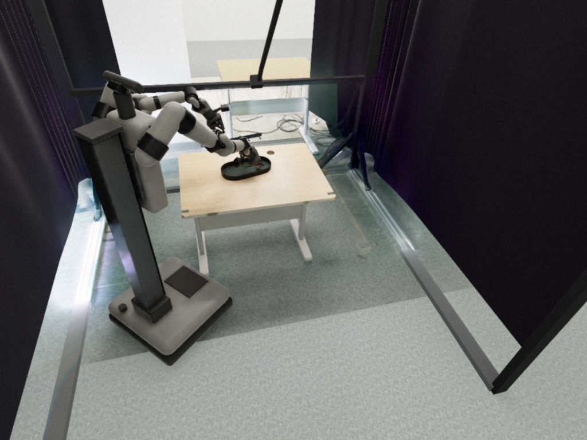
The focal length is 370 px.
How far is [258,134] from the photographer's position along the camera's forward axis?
2.112 metres

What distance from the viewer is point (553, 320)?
1498 mm

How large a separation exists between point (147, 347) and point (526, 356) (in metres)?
1.796

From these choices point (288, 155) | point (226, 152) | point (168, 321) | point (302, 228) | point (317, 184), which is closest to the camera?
point (226, 152)

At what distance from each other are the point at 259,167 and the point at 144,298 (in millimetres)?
935

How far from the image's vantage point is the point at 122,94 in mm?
1307

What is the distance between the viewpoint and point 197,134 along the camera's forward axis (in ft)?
4.689

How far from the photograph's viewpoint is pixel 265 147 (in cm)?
235.9

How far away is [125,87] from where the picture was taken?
1.294m

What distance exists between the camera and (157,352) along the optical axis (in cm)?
187.7

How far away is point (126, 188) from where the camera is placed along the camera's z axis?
57.09 inches

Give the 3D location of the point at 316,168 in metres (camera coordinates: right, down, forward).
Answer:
(0.137, -0.302, 2.199)

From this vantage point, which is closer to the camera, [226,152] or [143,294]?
[226,152]

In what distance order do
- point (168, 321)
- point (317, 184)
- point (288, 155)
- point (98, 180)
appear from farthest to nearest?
point (288, 155)
point (317, 184)
point (168, 321)
point (98, 180)

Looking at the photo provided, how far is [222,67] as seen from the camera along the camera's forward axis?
328.9cm

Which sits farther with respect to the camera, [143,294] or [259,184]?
[259,184]

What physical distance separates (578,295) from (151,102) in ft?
6.389

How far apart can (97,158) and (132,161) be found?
13.6 cm

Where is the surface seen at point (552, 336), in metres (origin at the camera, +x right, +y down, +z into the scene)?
(1.092, 0.490, 1.576)

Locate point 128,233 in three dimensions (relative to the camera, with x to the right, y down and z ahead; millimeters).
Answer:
(-684, 56, 1546)

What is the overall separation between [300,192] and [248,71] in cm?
174.1

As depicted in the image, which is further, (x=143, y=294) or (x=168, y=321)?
(x=168, y=321)

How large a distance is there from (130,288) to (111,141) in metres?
1.024
